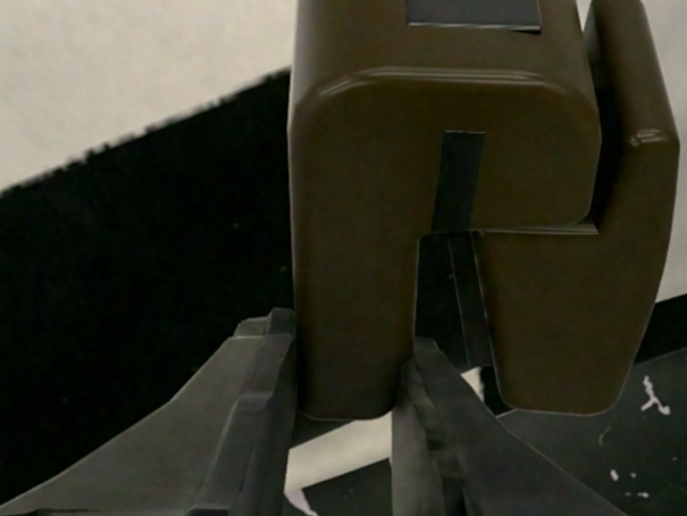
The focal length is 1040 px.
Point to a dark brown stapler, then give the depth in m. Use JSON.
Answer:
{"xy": [405, 28], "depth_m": 0.096}

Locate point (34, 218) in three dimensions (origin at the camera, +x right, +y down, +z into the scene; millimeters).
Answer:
(-65, -8, 217)

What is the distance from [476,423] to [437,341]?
0.522ft

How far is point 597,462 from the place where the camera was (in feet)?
1.226

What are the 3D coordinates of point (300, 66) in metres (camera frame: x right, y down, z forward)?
(-0.004, -0.019, 0.100)

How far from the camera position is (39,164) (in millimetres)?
209

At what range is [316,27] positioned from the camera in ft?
0.328

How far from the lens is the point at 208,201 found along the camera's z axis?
0.218 metres

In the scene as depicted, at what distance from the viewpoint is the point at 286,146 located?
0.212 m

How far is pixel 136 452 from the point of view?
9.1cm

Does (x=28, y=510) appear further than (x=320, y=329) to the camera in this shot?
No

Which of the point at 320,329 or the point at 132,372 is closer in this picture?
the point at 320,329

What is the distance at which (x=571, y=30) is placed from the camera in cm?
10.2

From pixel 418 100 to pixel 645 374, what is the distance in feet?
0.971

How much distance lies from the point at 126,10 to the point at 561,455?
0.809ft

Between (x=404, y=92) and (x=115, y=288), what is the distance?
14.8 cm

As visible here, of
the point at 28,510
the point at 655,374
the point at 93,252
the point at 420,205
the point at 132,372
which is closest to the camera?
the point at 28,510

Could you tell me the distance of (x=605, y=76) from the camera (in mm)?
107
